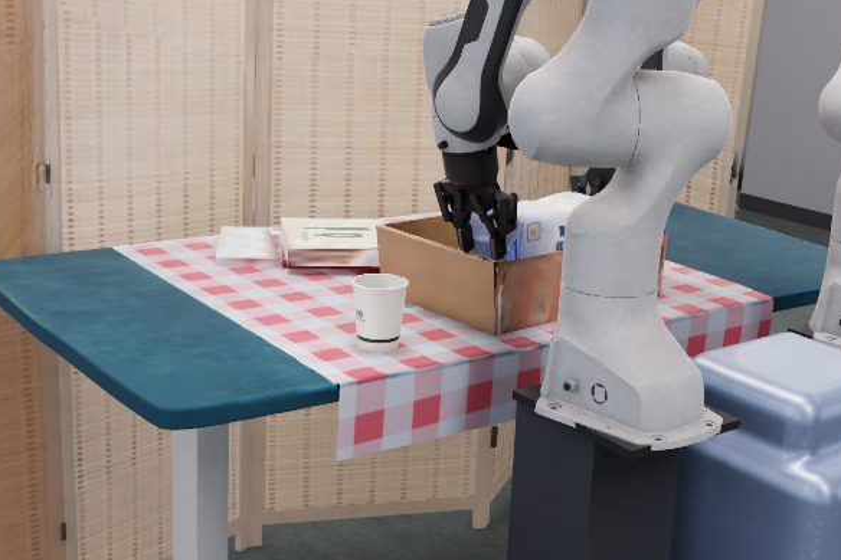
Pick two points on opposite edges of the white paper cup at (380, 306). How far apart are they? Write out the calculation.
True size ~ 10.6 cm
Edge pixels: (380, 273), (380, 350)
Apparent size = 350 - 273 = 77 px
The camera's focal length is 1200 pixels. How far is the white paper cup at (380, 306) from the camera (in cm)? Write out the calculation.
Depth = focal length * true size / apparent size = 1200 * 10.6 / 77 = 165.2 cm
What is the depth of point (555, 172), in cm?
283.7
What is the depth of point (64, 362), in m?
1.978
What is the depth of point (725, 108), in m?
1.328
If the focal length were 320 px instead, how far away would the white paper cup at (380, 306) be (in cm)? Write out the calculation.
Depth = focal length * true size / apparent size = 320 * 10.6 / 77 = 44.1 cm
